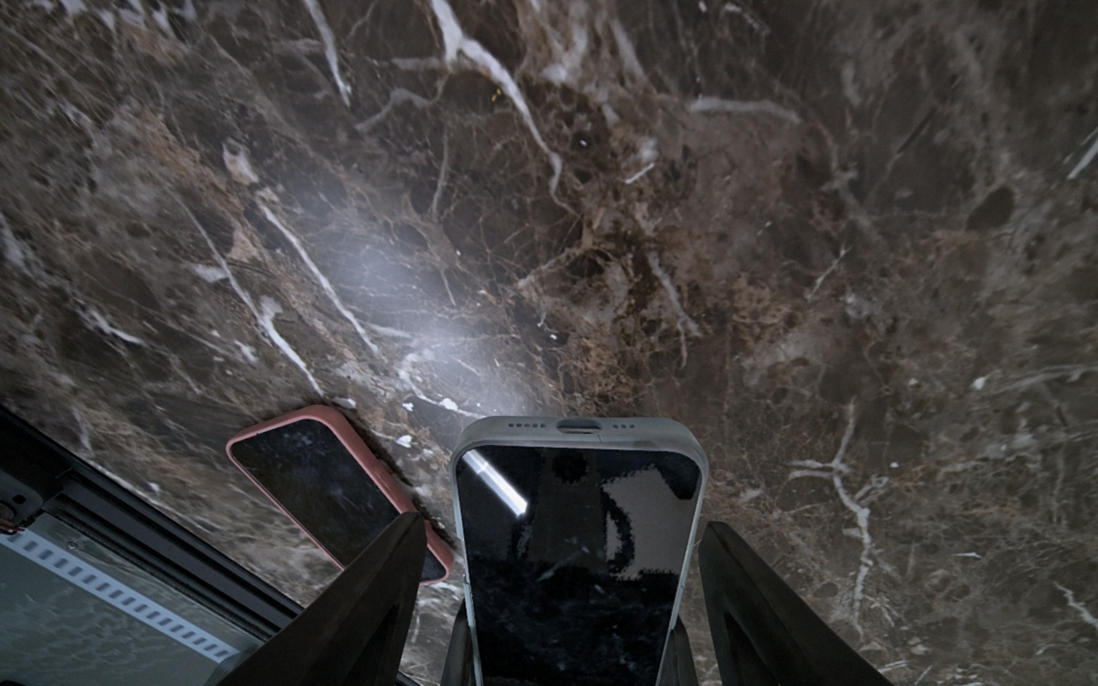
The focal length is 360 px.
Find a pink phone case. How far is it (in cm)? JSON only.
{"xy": [322, 413], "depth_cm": 19.3}
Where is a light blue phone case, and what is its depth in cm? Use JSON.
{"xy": [506, 425], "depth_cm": 10.2}
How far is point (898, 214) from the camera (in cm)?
14.8
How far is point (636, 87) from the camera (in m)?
0.133
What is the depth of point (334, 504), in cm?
22.1
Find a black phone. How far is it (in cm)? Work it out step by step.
Location: (612, 568)
Edges: (464, 561), (687, 561)
Size in the image = 687 - 464 = 223 px
Actual size ≈ 7.1 cm
Depth = focal length · actual size / size in the image = 360 · 7.1 / 223 = 11.5 cm
